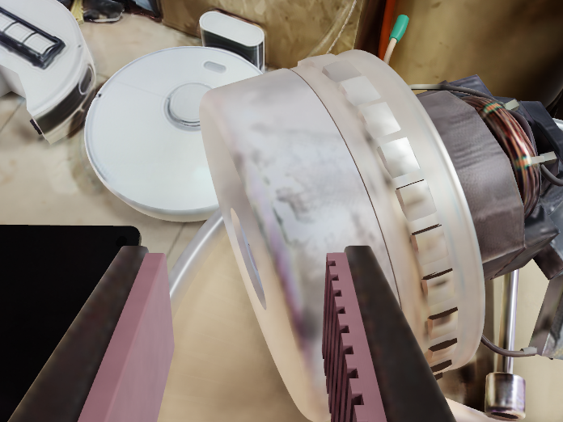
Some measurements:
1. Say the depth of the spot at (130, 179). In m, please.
0.913 meters from the camera.
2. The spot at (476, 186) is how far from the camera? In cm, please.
21.3 centimeters or so.
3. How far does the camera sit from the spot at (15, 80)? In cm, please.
102.6 centimeters or so.
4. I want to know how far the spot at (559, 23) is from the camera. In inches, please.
Its depth is about 32.2 inches.
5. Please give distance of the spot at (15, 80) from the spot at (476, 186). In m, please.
Around 1.014 meters.
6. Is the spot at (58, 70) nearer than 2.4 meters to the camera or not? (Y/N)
Y
